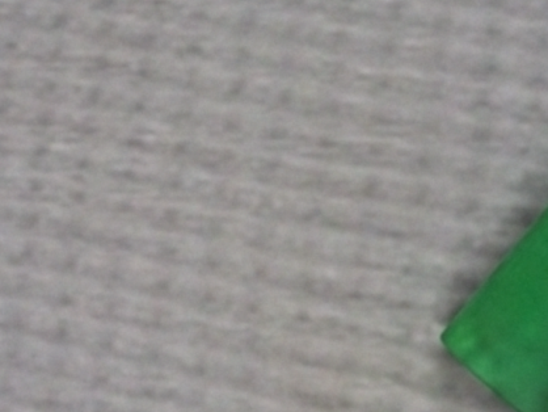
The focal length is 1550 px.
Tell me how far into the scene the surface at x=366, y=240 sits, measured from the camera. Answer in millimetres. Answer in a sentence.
The depth is 344 mm.
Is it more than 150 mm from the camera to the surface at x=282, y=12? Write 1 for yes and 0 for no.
1
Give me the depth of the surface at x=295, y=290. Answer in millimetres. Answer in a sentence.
It's about 347 mm away.
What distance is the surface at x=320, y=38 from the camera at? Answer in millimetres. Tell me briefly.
Depth: 351 mm.
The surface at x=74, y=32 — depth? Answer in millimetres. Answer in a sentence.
The camera is 365 mm from the surface at x=74, y=32.
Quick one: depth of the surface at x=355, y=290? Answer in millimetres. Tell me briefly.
Depth: 344 mm.
